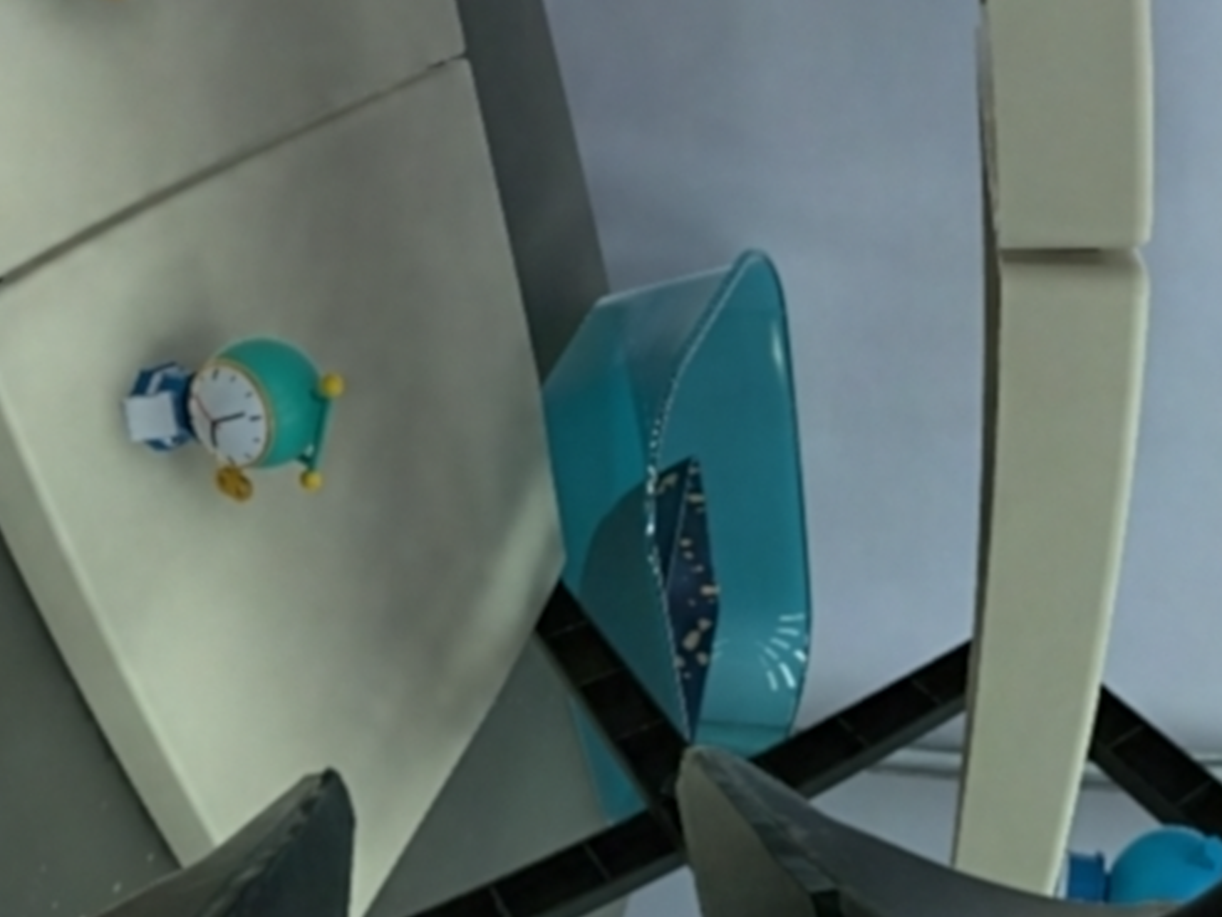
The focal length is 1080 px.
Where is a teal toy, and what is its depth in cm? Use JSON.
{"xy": [234, 415], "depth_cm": 21.8}
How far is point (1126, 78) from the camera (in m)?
0.099
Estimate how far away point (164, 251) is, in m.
0.247
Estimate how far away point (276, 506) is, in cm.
29.2
